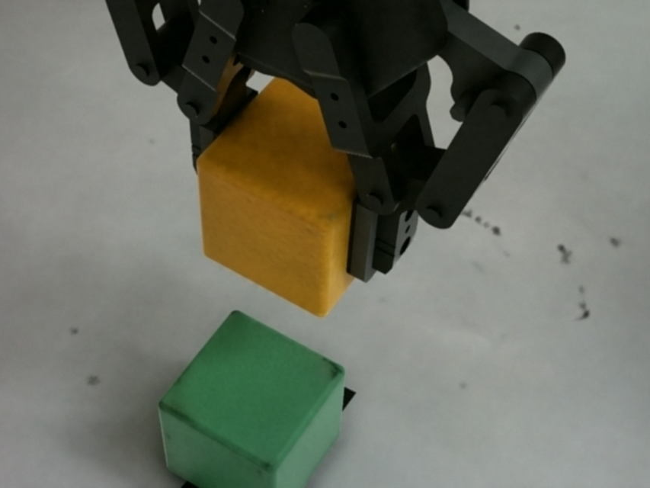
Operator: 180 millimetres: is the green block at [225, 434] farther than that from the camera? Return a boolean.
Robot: True
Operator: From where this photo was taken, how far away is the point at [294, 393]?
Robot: Its depth is about 406 millimetres.
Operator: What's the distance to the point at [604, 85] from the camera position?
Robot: Roughly 570 millimetres from the viewpoint.
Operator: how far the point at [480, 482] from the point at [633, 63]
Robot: Straight line: 241 millimetres.
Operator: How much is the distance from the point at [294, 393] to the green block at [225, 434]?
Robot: ~28 millimetres
